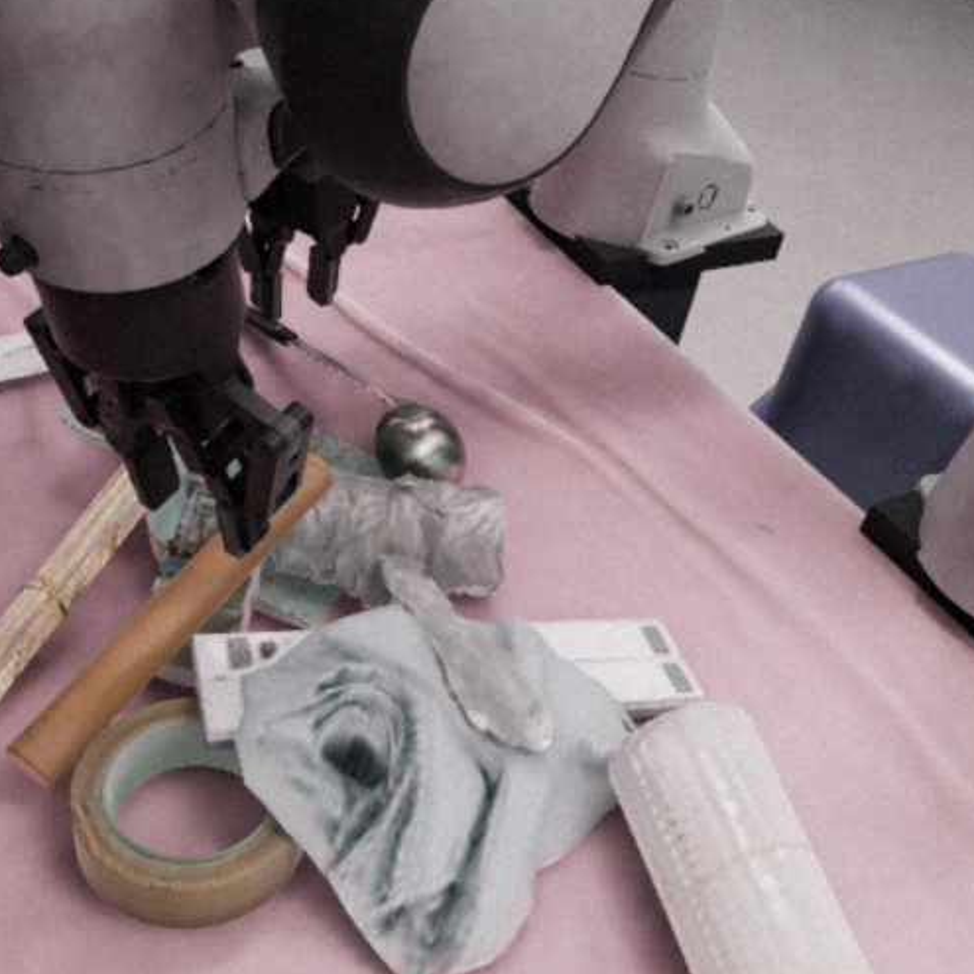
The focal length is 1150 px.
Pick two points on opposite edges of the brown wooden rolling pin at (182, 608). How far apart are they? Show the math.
Real size: about 21.9 cm
Opposite edges: (23, 771), (325, 464)
Size in the image = sqrt((325 - 23)^2 + (771 - 464)^2) = 431 px
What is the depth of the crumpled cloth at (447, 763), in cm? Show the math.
Real size: about 16.2 cm
Opposite edges: (336, 621), (535, 874)
Size in the image = sqrt((535 - 336)^2 + (874 - 621)^2) = 322 px
Distance from the camera = focal length * real size / size in the image = 1150 * 16.2 / 322 = 57.9 cm
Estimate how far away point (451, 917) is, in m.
0.52
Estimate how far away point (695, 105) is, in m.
0.94
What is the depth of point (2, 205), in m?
0.37
